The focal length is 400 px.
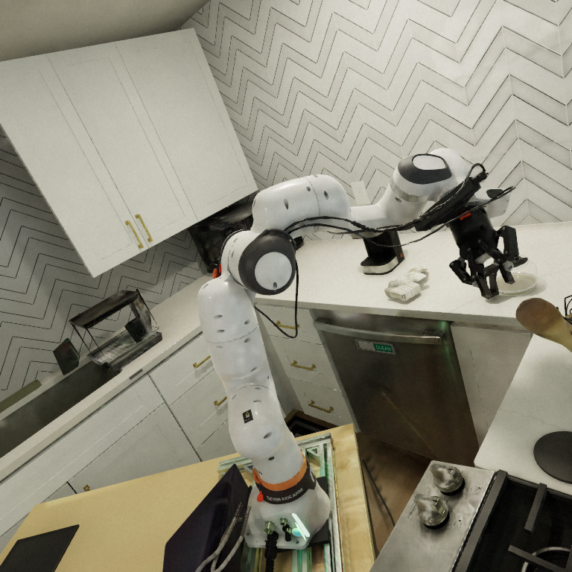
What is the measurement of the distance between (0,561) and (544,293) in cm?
185.9

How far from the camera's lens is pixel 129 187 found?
1.957m

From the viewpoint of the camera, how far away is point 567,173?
4.610 ft

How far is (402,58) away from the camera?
1.562 m

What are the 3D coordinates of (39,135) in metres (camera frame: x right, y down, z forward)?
(-1.043, -0.639, 1.704)

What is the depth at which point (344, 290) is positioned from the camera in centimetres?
166.0

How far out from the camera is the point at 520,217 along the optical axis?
62.18 inches

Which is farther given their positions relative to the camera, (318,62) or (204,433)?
(204,433)

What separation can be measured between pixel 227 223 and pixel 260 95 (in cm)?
69.0

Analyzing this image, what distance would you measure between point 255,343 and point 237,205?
1880mm

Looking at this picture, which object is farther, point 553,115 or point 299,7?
point 299,7

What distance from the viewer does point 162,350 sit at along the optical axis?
178.8 cm

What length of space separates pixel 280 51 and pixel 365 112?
0.520 m

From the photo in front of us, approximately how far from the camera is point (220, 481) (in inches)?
41.06

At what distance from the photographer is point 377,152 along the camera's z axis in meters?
1.837

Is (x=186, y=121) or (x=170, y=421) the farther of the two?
(x=186, y=121)

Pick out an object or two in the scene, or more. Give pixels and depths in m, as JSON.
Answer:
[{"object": "wooden spoon", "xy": [542, 320], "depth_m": 0.716}, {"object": "range knob", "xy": [439, 509], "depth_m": 0.690}, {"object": "stovetop grate", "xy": [462, 564], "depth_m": 0.602}]

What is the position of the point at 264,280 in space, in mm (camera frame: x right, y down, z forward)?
(-38, -10, 692)
